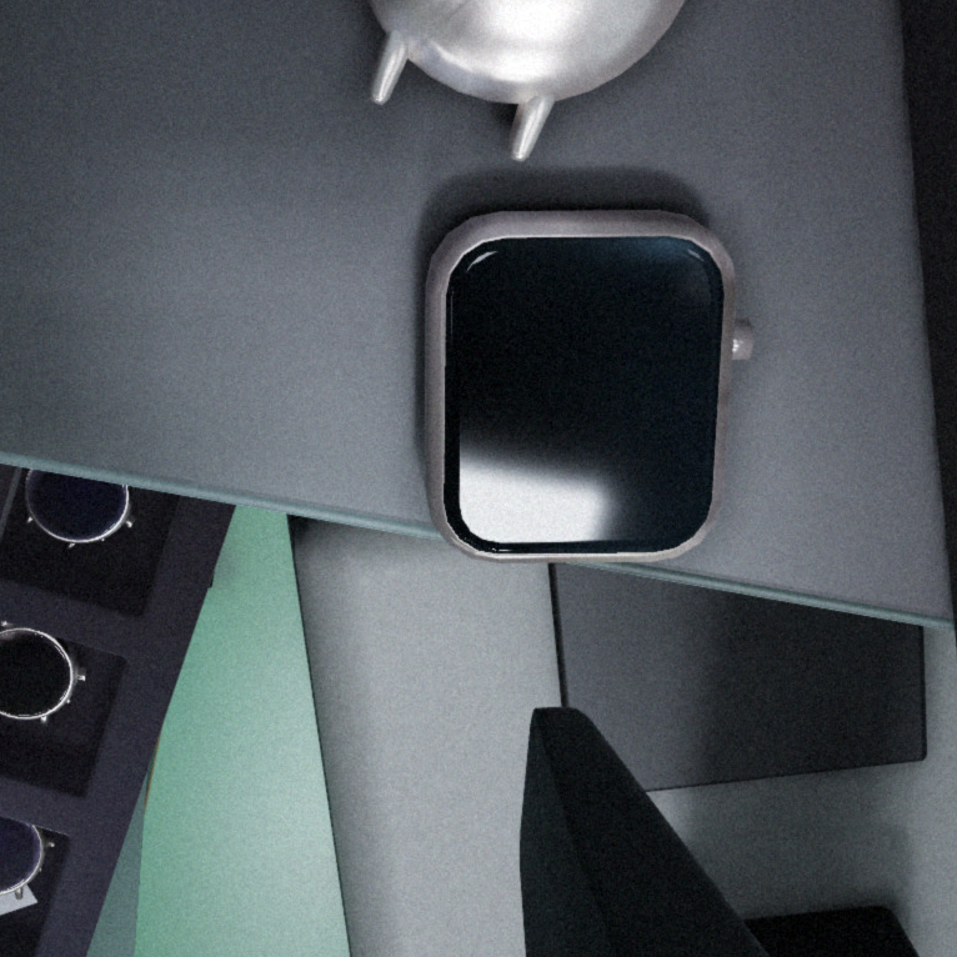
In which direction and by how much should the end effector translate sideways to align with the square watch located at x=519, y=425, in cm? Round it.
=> Best guess: 3 centimetres right.
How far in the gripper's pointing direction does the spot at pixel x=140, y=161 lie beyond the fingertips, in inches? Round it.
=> The spot at pixel x=140, y=161 is 4 inches ahead.
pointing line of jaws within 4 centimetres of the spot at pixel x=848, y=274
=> no
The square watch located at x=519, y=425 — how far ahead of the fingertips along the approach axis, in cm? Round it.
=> Something like 8 centimetres.
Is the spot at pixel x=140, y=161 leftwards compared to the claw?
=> yes
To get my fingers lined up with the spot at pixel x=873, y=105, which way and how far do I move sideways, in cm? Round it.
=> I'd say 8 centimetres right.
